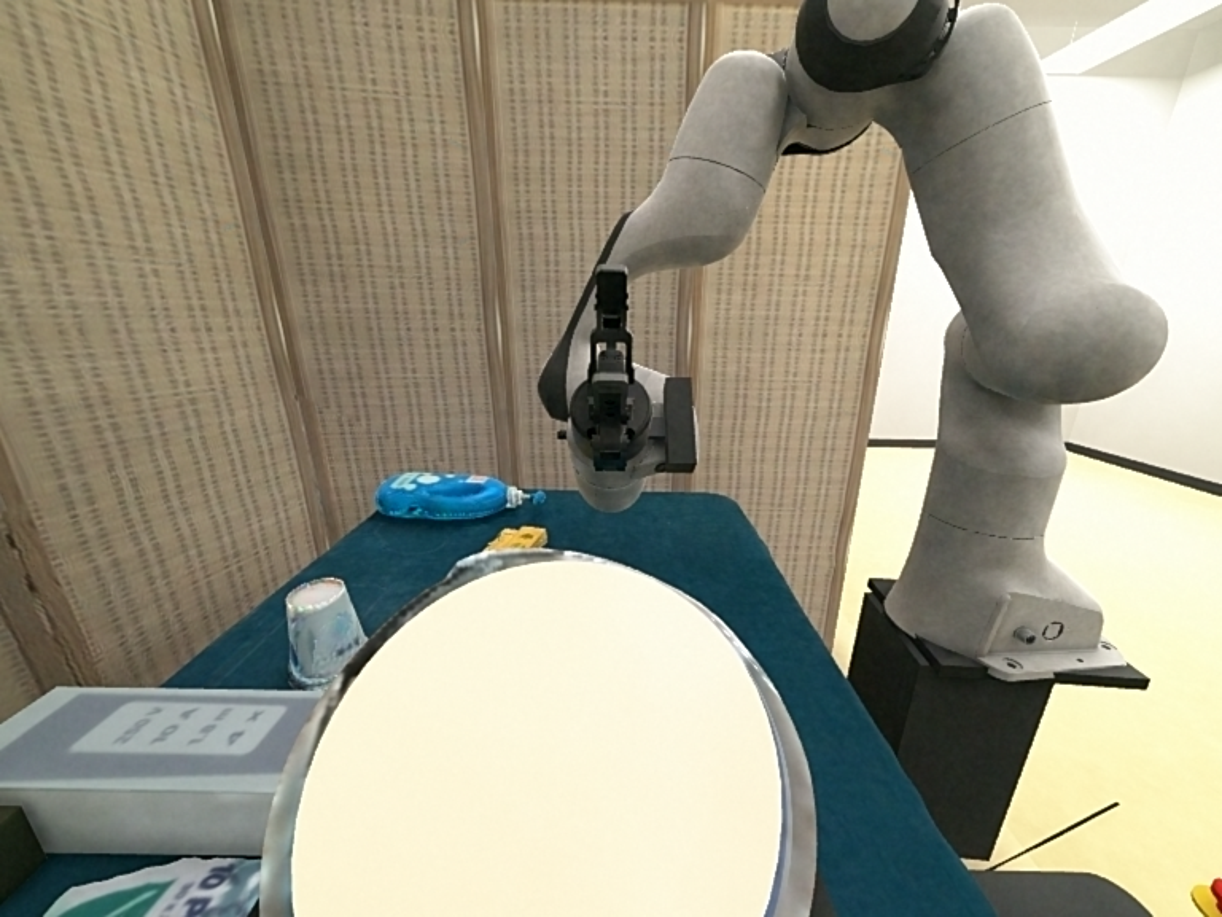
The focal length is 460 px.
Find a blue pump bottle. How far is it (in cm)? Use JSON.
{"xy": [459, 489], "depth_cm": 82.5}
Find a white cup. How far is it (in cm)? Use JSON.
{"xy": [304, 608], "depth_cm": 43.4}
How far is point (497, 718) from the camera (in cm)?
8.6
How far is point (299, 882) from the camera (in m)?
0.067
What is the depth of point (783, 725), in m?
0.086
